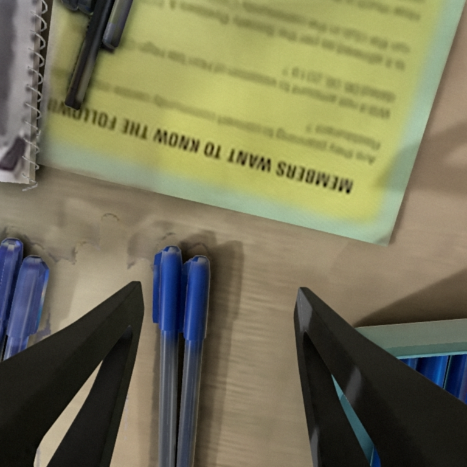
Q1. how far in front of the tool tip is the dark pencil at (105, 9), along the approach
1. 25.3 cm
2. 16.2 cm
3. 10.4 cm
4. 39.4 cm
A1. 3. 10.4 cm

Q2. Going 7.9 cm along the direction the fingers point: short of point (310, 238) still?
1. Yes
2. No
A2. 2. No

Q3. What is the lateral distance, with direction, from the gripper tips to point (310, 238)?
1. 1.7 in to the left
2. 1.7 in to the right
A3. 2. 1.7 in to the right

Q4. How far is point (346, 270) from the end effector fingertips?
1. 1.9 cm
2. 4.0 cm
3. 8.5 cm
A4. 3. 8.5 cm

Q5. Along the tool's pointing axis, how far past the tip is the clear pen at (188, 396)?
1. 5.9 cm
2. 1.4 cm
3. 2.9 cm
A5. 2. 1.4 cm

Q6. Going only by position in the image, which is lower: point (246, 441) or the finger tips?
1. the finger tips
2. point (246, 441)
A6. 2. point (246, 441)

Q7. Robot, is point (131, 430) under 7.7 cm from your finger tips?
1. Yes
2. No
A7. 2. No

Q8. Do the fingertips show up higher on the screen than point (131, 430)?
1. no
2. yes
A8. 2. yes

